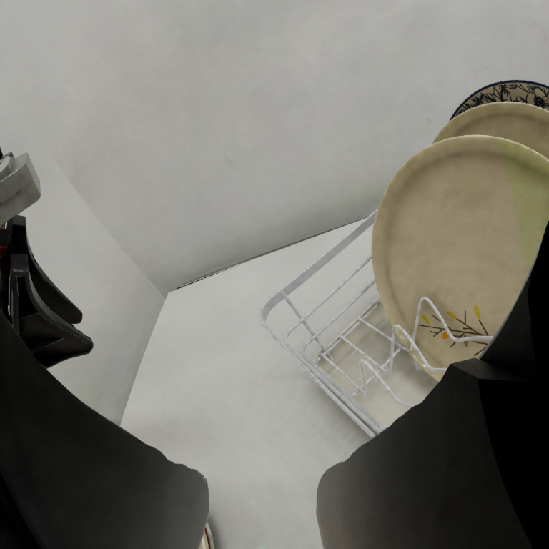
Query: To line the hand up with the surface at (279, 495), how far left or right, and how far up or down? In m, please.
Result: right: 0.01, then down: 0.18
Query: How much distance separates the camera from the surface at (526, 161)? In m, please. Just the number.
Result: 0.11
Query: Up or down, and how much, to bring the fingers in line with the surface at (526, 161) in the wrist camera picture? In m, please.
Result: up: 0.12
Query: What left-right shift would put the TCP in line with the surface at (56, 344)? In m, please.
Result: left: 0.18
Query: The surface at (56, 344): how far in front of the fingers, along the direction the hand points? In m, please. Just the number.
Result: 0.13
